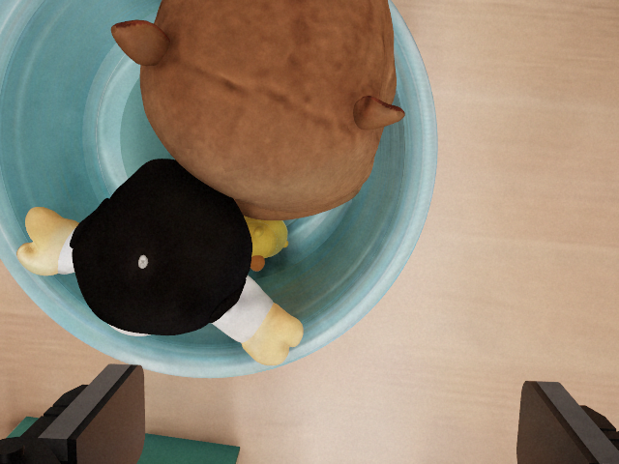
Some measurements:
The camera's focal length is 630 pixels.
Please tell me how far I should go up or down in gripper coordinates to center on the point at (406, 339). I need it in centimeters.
Shift 8.1 cm down.
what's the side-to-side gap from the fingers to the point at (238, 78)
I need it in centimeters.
It comes to 3.3 cm to the left.
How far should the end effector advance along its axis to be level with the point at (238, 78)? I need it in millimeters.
Something like 79 mm.
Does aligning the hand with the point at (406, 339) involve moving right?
yes
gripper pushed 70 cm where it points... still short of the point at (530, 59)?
no
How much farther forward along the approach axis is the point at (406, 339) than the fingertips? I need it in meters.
The point at (406, 339) is 0.276 m ahead.
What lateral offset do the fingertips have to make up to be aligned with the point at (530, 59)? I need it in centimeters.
Around 12.1 cm to the right.
